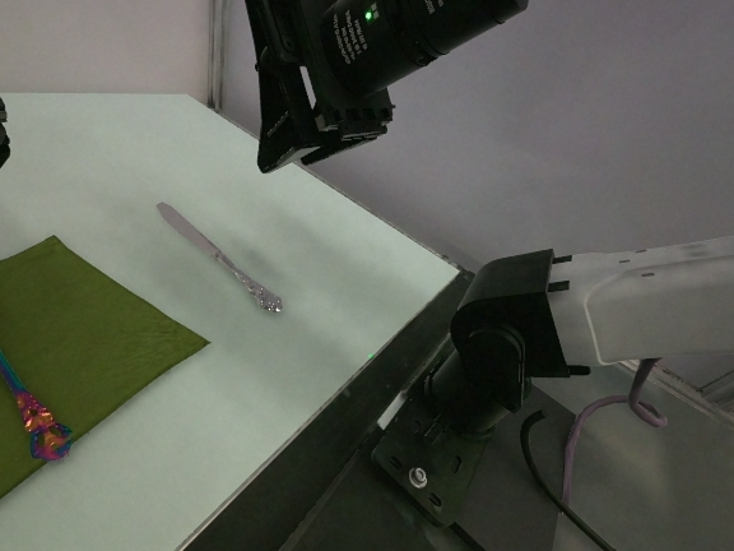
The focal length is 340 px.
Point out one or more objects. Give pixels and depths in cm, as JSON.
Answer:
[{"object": "silver knife", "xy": [181, 226], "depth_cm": 39.4}, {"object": "purple blue metal fork", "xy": [43, 418], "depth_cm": 20.7}]

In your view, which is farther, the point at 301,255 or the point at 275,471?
the point at 301,255

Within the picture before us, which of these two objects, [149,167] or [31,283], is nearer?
[31,283]

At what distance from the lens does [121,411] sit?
9.09 inches

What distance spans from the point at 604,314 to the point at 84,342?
1.195ft

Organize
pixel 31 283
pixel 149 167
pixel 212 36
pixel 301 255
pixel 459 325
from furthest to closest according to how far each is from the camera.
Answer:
pixel 212 36 → pixel 149 167 → pixel 301 255 → pixel 31 283 → pixel 459 325

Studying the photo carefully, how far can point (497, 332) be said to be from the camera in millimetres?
214

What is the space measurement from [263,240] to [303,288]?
9.6 centimetres

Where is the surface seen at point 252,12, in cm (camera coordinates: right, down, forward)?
(-7.4, -16.7, 21.0)

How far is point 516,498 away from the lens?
27.0 centimetres

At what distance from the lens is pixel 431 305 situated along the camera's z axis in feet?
1.535

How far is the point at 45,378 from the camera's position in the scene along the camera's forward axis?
0.746 feet

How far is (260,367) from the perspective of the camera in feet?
0.961

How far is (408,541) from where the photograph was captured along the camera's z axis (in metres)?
0.233

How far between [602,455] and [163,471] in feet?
1.274

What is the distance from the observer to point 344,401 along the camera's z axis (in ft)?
1.040

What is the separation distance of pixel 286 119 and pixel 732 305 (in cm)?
26.6

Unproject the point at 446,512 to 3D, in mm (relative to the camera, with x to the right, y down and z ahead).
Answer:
(54, 165, 241)
